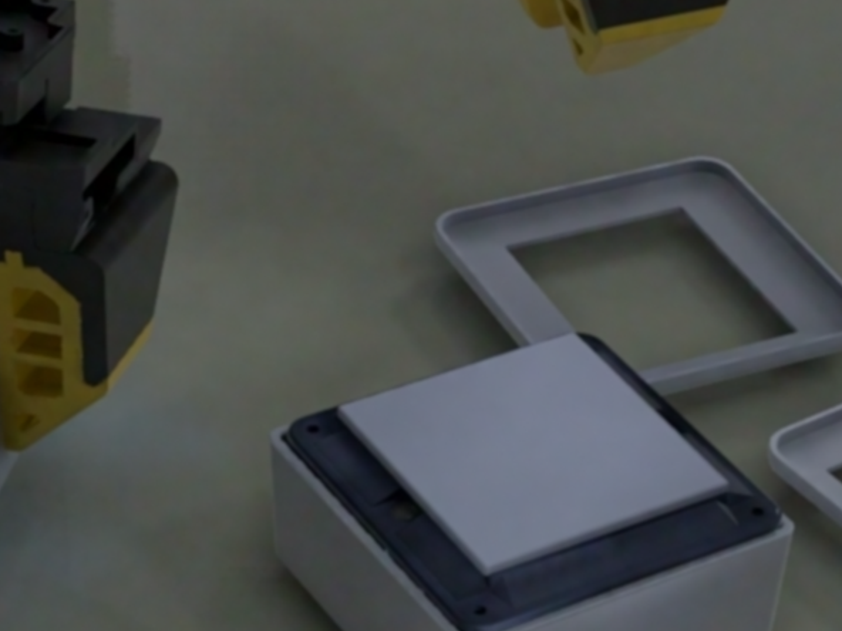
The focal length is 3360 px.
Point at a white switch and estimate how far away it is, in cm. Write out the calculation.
Location: (534, 478)
Edges: (327, 611), (726, 456)
Apparent span = sqrt((726 - 327)^2 + (611 - 456)^2) = 428 px
Real span: about 9.5 cm
Depth = focal length * real span / apparent span = 3360 * 9.5 / 428 = 74.6 cm
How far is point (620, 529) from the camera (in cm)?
72.0
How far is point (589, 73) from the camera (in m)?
0.85
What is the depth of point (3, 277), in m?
0.72
